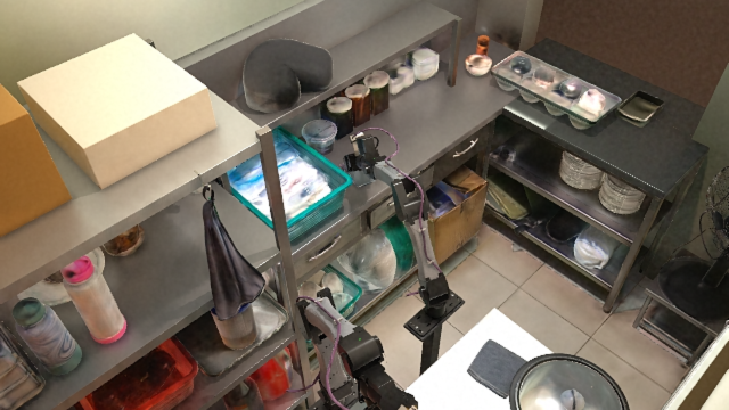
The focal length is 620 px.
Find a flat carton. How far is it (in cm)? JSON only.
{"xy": [112, 120], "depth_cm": 139.1}
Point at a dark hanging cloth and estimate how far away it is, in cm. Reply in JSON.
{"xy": [227, 261], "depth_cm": 162.3}
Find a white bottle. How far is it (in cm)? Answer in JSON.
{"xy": [106, 313], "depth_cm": 155.8}
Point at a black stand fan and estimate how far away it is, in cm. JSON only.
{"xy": [685, 285], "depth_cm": 261.0}
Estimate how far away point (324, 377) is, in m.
1.64
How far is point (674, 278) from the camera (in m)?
2.64
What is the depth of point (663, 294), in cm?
261.9
